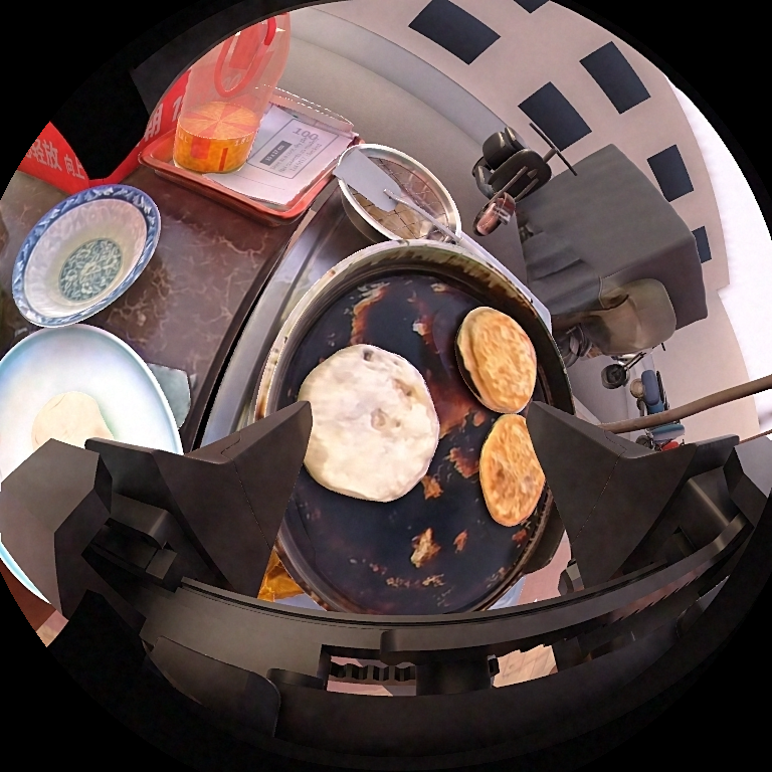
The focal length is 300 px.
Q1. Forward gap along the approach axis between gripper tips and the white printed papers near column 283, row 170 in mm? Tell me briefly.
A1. Something like 344 millimeters.

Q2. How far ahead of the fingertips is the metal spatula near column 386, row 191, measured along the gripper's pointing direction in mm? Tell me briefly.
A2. Estimated 361 millimeters.

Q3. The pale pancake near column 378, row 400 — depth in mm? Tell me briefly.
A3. Maybe 320 millimeters.

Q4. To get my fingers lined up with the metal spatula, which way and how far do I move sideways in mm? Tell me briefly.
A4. Roughly 27 millimeters left for the metal spatula.

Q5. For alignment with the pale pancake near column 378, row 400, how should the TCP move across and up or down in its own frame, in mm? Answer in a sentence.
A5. Move 29 millimeters left and 91 millimeters down.

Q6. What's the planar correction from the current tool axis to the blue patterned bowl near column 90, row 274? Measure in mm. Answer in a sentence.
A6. Shift 326 millimeters left and 87 millimeters up.

